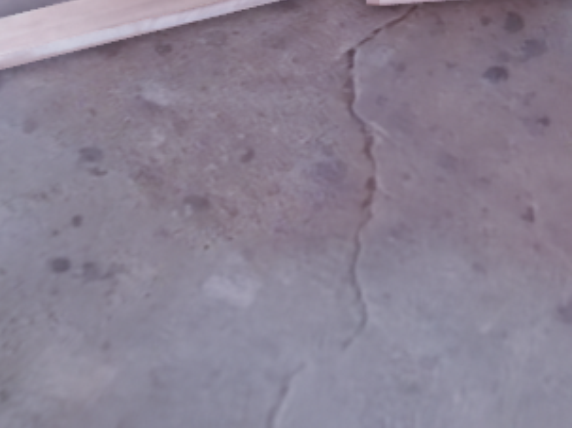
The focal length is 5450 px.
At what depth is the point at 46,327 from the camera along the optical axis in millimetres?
4203

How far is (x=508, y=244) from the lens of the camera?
4244 mm

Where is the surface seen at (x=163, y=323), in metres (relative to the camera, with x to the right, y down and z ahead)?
(-0.094, 0.084, 4.202)

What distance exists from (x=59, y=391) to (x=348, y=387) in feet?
0.722

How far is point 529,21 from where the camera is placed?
440.4 cm

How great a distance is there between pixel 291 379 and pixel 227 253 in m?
0.139

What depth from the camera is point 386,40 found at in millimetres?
4395

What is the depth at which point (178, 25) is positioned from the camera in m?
4.410

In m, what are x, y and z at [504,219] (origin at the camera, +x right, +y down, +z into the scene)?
(0.171, 0.004, 4.261)

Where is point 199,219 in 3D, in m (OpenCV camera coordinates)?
(-0.068, 0.004, 4.272)

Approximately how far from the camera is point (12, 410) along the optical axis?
414.9 cm

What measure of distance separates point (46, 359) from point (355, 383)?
23.9 centimetres

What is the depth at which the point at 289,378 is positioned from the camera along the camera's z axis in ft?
13.651

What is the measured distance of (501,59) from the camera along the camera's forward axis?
14.360 ft

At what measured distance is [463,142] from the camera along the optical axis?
4318 millimetres
